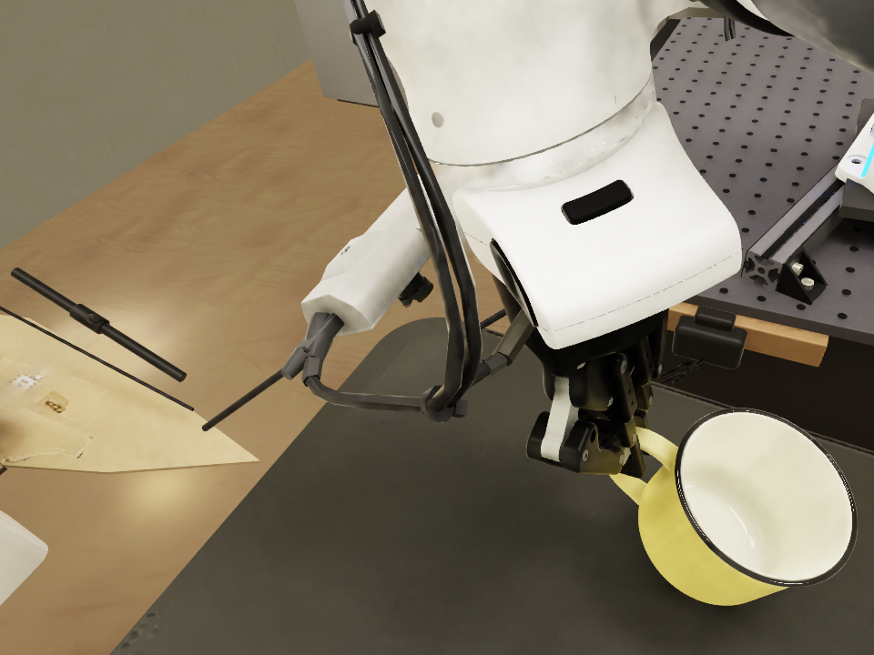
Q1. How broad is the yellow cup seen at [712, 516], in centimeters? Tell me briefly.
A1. The yellow cup seen at [712, 516] is roughly 11.3 cm across.

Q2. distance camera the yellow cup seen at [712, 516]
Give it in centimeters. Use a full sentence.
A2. The scene depth at the yellow cup seen at [712, 516] is 39.5 cm.

